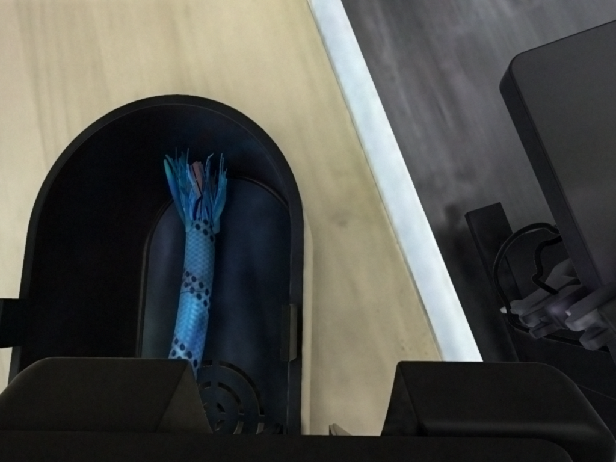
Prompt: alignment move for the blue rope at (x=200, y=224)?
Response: 4.5 centimetres to the left, 5.6 centimetres up

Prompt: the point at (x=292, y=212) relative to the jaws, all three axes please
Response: 0.4 centimetres to the left, 7.9 centimetres up, 1.4 centimetres forward

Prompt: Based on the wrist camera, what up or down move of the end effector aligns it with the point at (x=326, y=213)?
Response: 5.6 centimetres up

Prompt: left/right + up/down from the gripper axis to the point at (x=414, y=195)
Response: 5.7 centimetres to the right, 4.7 centimetres up

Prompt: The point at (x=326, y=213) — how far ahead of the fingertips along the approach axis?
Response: ~6.8 centimetres

